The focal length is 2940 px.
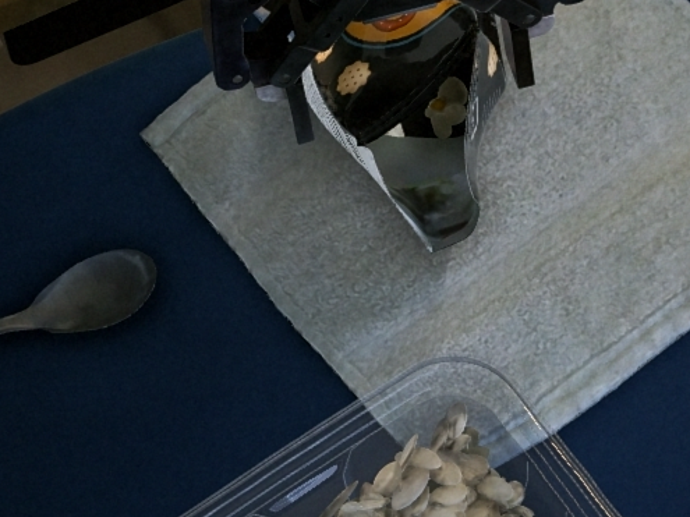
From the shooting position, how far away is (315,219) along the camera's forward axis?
1.276m

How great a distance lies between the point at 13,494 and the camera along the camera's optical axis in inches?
48.30

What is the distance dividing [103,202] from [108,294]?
46 millimetres

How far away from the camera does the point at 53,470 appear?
4.039ft

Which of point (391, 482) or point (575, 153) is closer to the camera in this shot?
point (391, 482)

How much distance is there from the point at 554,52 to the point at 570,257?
102mm

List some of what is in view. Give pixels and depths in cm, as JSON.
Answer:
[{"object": "silver spoon", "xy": [112, 283], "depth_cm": 126.5}]

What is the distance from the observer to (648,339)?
4.085 ft

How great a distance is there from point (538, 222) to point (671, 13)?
0.122m

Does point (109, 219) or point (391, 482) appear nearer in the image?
point (391, 482)

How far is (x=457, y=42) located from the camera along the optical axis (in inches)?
47.04

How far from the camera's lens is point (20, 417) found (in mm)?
1242

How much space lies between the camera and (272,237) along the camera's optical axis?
127.3cm

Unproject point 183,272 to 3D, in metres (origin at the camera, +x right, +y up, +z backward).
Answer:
(-0.070, -0.006, -1.270)

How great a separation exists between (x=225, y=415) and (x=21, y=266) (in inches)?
4.50

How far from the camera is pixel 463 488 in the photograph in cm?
118.4

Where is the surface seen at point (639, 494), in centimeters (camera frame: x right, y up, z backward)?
(12.2, -9.8, -121.9)
